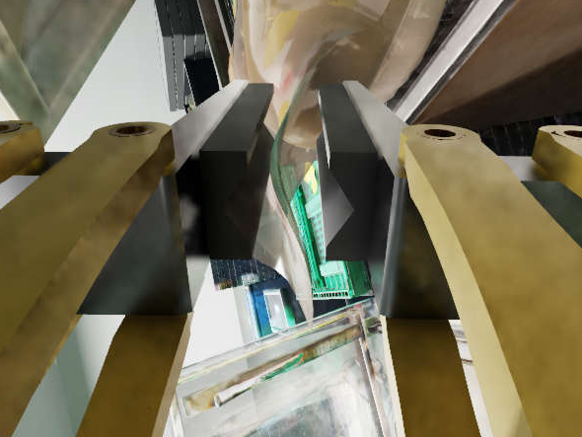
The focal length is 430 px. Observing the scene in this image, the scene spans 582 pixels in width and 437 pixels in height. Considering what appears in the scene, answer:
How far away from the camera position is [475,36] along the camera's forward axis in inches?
20.50

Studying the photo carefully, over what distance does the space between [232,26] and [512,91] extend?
490 mm

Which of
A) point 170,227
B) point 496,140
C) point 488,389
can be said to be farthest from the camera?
point 496,140

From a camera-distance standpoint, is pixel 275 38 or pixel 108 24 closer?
pixel 275 38

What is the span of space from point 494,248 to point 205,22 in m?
0.869

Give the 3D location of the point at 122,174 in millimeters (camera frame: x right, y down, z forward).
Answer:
(-16, -4, 42)

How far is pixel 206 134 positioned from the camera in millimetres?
73

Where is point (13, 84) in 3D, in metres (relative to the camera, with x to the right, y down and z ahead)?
(-0.347, -0.168, 0.538)

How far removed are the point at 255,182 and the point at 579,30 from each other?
695 millimetres

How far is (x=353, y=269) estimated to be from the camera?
78.8cm

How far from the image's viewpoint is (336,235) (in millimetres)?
73

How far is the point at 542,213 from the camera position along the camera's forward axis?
3.4cm

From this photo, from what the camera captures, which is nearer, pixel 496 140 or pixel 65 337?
pixel 65 337

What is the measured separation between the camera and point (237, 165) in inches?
2.68

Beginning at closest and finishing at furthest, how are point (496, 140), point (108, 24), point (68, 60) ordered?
point (68, 60) < point (108, 24) < point (496, 140)

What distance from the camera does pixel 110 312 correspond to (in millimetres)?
64

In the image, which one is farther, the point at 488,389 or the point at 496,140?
the point at 496,140

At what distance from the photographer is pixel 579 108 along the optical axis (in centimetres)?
89.7

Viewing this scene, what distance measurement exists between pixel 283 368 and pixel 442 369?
1.984 feet

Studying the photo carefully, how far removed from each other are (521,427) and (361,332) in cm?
77.7

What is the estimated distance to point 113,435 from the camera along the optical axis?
0.047m

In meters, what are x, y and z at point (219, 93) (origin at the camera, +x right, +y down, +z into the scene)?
(-0.018, -0.031, 0.107)

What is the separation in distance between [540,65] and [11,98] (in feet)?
2.488
